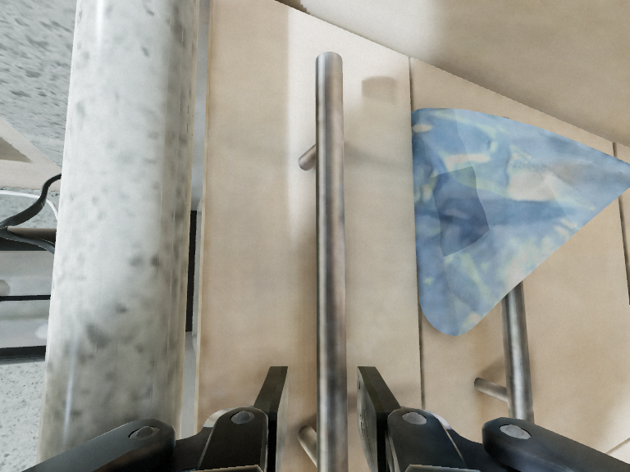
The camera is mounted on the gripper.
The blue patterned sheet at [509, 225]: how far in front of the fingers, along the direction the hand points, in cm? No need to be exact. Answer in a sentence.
The axial distance from the jaws to the blue patterned sheet at [509, 225] is 3 cm.

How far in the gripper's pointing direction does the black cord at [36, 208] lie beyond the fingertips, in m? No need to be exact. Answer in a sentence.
Moving straight along its axis, the tool tip reaches the level of the black cord at [36, 208] after 0.09 m.

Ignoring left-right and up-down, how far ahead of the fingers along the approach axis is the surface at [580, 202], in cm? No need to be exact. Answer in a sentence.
The approach-axis offset between the TCP and the surface at [580, 202] is 2 cm.

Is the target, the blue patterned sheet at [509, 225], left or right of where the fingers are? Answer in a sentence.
Measured against the claw, the blue patterned sheet at [509, 225] lies right.

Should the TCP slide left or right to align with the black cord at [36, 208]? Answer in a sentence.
Relative to the end effector, the black cord at [36, 208] falls on the left.

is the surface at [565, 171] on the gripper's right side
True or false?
True

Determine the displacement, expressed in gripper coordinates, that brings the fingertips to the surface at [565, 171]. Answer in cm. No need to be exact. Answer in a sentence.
The gripper should go 12 cm to the right, 9 cm up and 2 cm forward.

